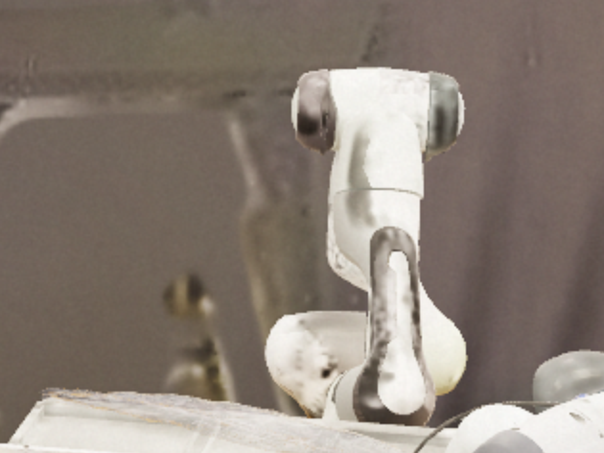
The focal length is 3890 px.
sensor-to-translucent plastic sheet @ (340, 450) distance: 445 cm
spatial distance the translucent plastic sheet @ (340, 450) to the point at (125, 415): 30 cm
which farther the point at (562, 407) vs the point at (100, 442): The point at (100, 442)
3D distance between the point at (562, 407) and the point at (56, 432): 121 cm
